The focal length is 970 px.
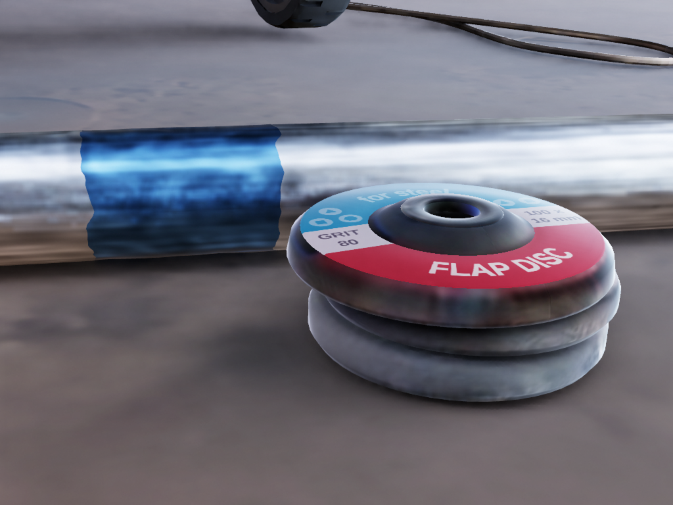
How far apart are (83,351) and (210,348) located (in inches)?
1.39

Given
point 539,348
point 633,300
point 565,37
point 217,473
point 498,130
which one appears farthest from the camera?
point 565,37

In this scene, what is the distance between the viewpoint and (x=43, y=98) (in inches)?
22.02

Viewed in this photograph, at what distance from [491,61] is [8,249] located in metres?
0.49

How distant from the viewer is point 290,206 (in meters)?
0.32

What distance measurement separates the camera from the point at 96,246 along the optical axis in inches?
12.45

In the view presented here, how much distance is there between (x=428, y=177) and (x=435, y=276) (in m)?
0.10

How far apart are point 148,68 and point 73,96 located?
95 mm

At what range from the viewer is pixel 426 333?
244mm

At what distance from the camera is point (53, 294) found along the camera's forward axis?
0.31 metres

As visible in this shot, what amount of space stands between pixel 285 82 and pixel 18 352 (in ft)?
1.27

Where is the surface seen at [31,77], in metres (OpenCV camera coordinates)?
(-0.194, -0.111, 0.615)

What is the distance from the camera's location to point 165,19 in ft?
2.85

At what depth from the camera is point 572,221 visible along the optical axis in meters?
0.28

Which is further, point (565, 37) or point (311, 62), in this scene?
point (565, 37)

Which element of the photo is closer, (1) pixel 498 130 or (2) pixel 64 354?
(2) pixel 64 354

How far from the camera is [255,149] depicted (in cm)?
32.2

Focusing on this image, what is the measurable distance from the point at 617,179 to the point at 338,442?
17.0 cm

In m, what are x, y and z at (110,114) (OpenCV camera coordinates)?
(-0.123, -0.075, 0.529)

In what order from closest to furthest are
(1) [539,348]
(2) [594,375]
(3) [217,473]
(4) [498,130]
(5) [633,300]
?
(3) [217,473] → (1) [539,348] → (2) [594,375] → (5) [633,300] → (4) [498,130]

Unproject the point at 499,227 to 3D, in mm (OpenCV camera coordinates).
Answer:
(44, -7, 263)

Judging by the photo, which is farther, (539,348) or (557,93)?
(557,93)

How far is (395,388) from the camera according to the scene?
0.829ft
